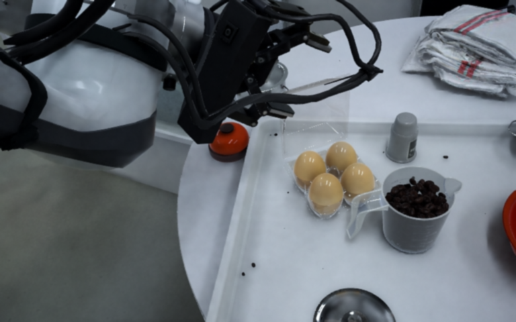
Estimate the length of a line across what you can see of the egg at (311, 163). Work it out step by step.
Real size ~ 4.2 cm
Edges: (295, 174), (321, 157)
Size in pixels = sqrt((321 - 295)**2 + (174 - 157)**2) = 31 px
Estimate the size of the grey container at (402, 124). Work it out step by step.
Real size ~ 7.9 cm
Edges: (399, 163), (404, 112)
Size in pixels = sqrt((404 - 399)**2 + (163 - 112)**2) = 51 px
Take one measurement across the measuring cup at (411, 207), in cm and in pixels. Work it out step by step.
Real size ~ 10.2 cm
Edges: (356, 195), (447, 216)
Size in pixels = sqrt((447 - 356)**2 + (216 - 195)**2) = 93 px
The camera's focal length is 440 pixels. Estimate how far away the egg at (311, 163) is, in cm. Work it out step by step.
Distance = focal length * real size / size in pixels = 440 * 4.2 / 31 = 59.6 cm
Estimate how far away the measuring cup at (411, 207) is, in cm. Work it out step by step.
Distance = focal length * real size / size in pixels = 440 * 10.2 / 93 = 48.3 cm
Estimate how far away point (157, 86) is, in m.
0.327
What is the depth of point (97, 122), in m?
0.279
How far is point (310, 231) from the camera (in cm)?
58.9
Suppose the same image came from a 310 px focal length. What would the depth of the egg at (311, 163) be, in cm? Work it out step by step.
Distance = focal length * real size / size in pixels = 310 * 4.2 / 31 = 42.0 cm
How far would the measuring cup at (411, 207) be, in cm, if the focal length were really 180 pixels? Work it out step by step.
Distance = focal length * real size / size in pixels = 180 * 10.2 / 93 = 19.7 cm
